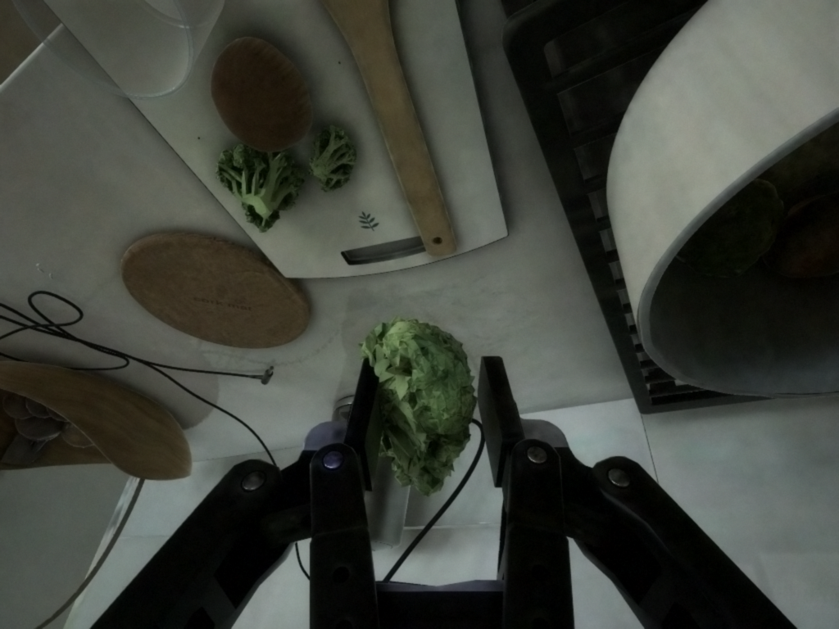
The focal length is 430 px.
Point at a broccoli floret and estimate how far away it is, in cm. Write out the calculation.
Position in the image: (229, 169)
Opposite edges: (238, 145), (285, 210)
Apparent size = √((285 - 238)² + (210 - 145)²) = 80 px
Actual size ≈ 5.3 cm
Distance = focal length × actual size / apparent size = 430 × 5.3 / 80 = 28.5 cm
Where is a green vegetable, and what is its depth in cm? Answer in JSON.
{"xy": [421, 355], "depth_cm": 11.8}
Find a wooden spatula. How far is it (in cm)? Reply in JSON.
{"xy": [382, 70], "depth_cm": 24.5}
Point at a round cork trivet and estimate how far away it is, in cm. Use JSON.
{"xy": [188, 264], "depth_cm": 40.6}
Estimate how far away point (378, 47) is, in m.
0.235
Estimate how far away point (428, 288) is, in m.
0.427
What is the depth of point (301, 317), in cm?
46.6
